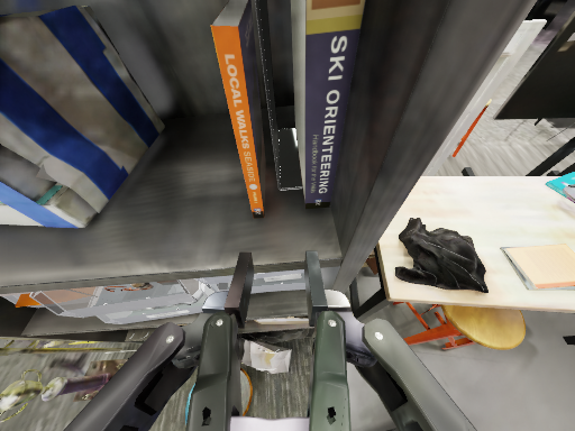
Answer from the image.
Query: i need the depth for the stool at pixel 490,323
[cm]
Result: 86.3
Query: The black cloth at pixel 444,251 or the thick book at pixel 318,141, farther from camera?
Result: black cloth
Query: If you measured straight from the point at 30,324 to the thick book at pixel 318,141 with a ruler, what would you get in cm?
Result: 96.1
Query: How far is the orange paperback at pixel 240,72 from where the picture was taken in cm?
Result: 12.2
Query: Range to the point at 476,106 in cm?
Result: 130.9
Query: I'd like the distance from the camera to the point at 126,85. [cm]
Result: 31.8
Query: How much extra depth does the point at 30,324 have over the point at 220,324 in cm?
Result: 48.8
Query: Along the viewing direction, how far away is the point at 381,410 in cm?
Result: 116.9
